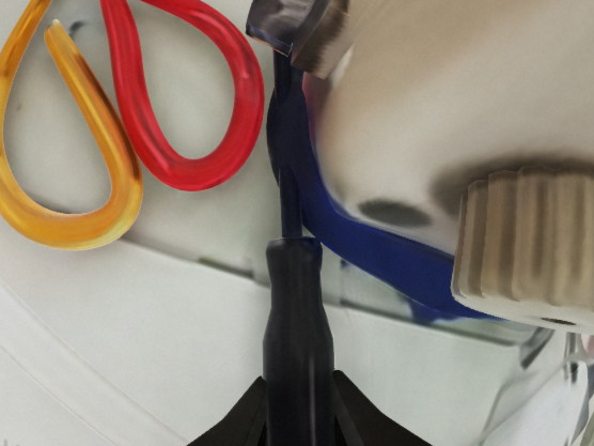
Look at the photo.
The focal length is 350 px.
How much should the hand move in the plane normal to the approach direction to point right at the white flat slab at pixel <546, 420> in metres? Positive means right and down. (+0.142, +0.065)
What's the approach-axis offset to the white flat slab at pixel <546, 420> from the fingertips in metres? 0.020
